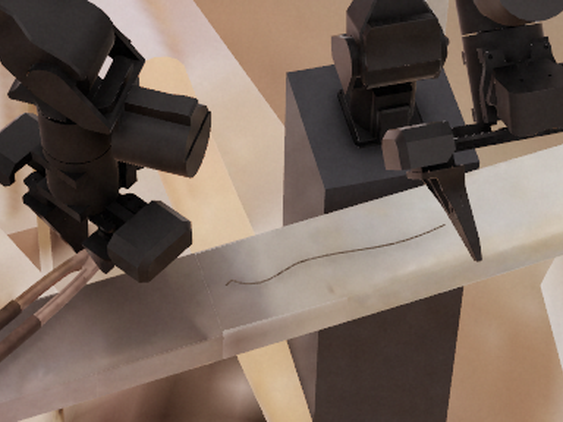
How much distance separates the camera from the surface at (97, 120)?
[A] 0.90 meters
[B] 0.48 meters
[C] 1.69 meters
[D] 0.26 meters
C
How much distance separates the camera from the surface at (392, 84)?
[A] 1.92 meters
[B] 1.26 meters
A
How much distance separates the camera from the surface at (56, 148)?
[A] 0.87 meters
[B] 0.44 meters
[C] 1.75 meters
C
How much distance separates the camera from the surface at (320, 254)?
[A] 1.92 meters
[B] 2.97 meters
A
How much distance separates the camera from the surface at (291, 406)?
[A] 2.28 meters
[B] 1.22 meters
A
How much distance separates the camera from the surface at (367, 147)?
[A] 2.88 meters
[B] 1.39 meters
[C] 4.13 meters
[D] 2.00 meters
D
